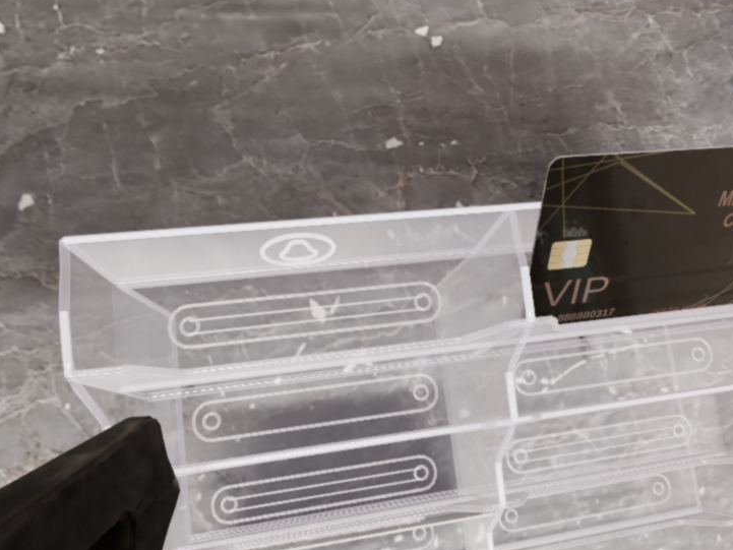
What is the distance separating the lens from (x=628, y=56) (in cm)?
26.4

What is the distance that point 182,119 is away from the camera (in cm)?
23.9

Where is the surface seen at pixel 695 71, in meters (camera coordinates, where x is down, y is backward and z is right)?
(-0.096, -0.266, 0.157)

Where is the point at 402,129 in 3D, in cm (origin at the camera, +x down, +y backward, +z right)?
(-6.0, -24.6, 1.6)

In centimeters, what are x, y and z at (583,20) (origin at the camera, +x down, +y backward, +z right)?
(-11.7, -26.5, 10.1)

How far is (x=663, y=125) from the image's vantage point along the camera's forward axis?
10.18 inches

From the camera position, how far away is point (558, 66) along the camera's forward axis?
25.9cm

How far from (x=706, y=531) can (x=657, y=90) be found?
7.66 inches

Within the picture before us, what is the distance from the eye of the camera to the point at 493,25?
0.260m

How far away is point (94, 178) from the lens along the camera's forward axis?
0.757 feet

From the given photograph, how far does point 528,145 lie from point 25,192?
197 mm

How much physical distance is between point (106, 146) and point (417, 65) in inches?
5.05

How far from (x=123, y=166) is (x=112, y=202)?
0.049ft

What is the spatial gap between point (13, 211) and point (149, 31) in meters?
0.087

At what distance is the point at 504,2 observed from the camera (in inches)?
10.37

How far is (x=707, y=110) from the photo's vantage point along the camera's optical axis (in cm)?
26.2

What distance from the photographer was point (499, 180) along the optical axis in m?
0.246
